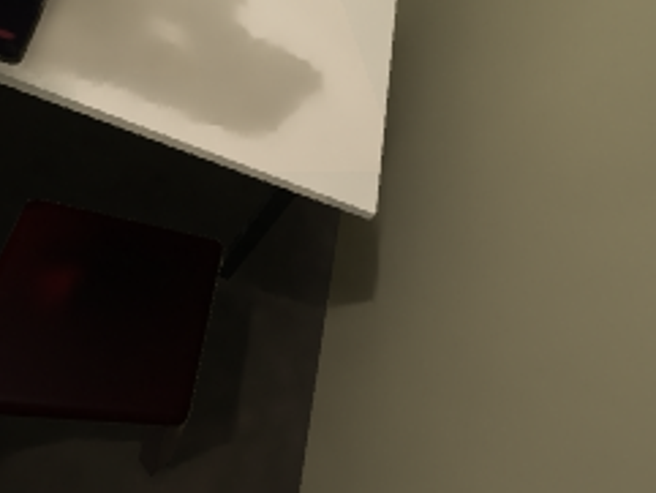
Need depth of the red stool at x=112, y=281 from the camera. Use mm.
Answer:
819 millimetres
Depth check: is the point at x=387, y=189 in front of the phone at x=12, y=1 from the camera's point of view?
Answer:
nope
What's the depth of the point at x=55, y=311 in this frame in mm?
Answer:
773 millimetres
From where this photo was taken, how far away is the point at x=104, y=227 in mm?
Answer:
844 millimetres
